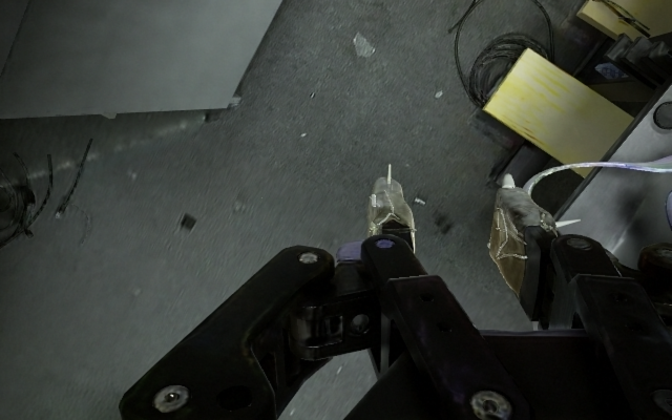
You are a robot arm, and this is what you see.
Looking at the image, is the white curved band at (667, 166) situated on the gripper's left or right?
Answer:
right
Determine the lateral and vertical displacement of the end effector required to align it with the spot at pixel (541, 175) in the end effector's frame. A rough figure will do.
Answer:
10cm to the right / 5cm down
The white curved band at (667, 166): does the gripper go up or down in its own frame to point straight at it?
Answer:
down
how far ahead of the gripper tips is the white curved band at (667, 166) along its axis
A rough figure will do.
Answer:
roughly 20cm
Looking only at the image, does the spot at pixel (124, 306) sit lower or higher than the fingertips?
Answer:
lower
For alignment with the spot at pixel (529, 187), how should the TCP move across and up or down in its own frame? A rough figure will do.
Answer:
9cm to the right / 6cm down
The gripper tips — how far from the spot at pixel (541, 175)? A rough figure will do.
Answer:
roughly 22cm
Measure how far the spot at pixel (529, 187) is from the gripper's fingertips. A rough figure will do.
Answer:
roughly 21cm
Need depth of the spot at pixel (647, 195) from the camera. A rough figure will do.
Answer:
roughly 42cm
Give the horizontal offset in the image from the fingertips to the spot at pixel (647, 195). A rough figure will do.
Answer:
21cm to the right
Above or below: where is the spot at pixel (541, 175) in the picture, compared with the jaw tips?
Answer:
above
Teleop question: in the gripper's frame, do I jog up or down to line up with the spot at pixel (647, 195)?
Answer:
down
